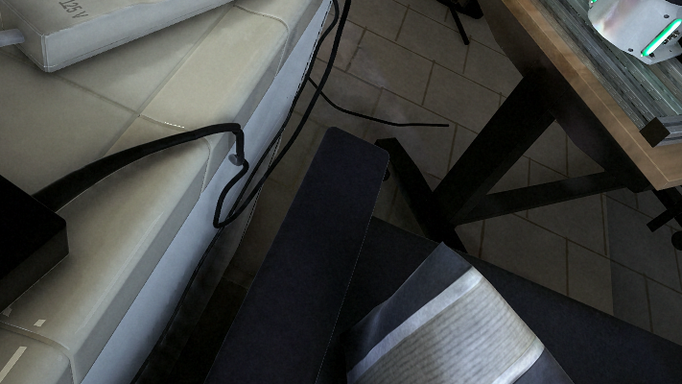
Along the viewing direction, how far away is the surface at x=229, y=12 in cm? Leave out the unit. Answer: 44.6
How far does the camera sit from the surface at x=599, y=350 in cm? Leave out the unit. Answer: 101.4
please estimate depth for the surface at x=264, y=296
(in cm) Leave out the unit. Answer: 62.4
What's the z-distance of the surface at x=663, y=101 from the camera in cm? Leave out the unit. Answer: 98.2
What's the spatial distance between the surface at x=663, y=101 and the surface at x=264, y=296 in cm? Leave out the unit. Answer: 82.1
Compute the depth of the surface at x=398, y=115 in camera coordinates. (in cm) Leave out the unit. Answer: 190.1
